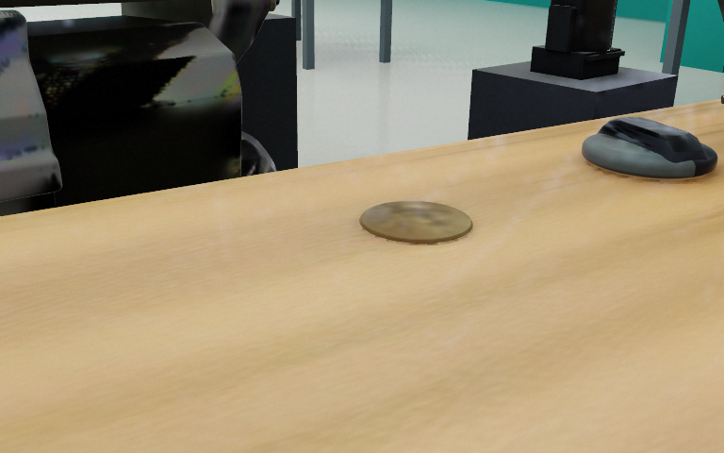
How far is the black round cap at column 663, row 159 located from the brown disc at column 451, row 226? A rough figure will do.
15 centimeters
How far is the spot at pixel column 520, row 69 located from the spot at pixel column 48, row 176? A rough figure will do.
45 centimeters
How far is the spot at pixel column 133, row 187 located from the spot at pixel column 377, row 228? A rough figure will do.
41 centimeters
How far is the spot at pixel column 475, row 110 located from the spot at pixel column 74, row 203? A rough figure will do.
39 centimeters
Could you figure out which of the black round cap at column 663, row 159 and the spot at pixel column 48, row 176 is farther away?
the spot at pixel column 48, row 176
